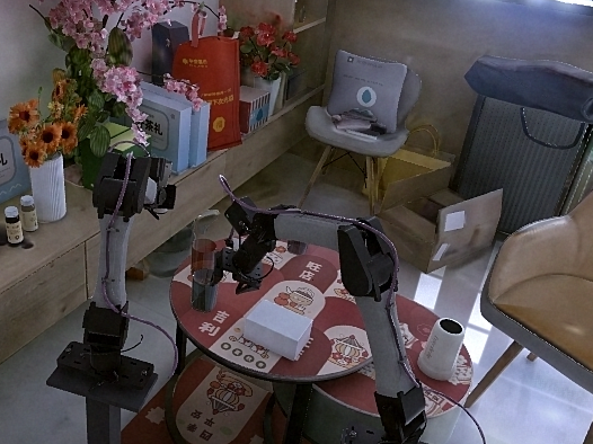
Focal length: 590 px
Q: If you measured from the camera, how much farther would the point at (345, 196) be than the point at (581, 47)? (in cm) Answer in a sentence.
A: From the viewpoint, the point at (345, 196) is farther than the point at (581, 47) by approximately 46 centimeters.
Q: How far back from the lens is the point at (364, 94)? (in cm) Answer in a sentence.
A: As far as I can tell, the point at (364, 94) is 274 centimeters from the camera.
Q: The point at (293, 12): less than 190 centimeters from camera? True or false?
A: false
Q: distance camera the point at (383, 215)
(in cm) Answer in a sentence.
A: In camera coordinates, the point at (383, 215) has a depth of 257 centimeters.
Q: What's the depth to the point at (417, 291)? (in cm) Answer in a sentence.
A: The distance from the camera to the point at (417, 291) is 240 centimeters.
Q: the depth at the point at (478, 100)? (in cm) Answer in a sentence.
A: The point at (478, 100) sits 270 centimeters from the camera.
Q: How far off is the point at (417, 291) from the point at (345, 196)? (in cm) Answer in a sentence.
A: The real-world distance between the point at (345, 196) and the point at (417, 291) is approximately 77 centimeters.
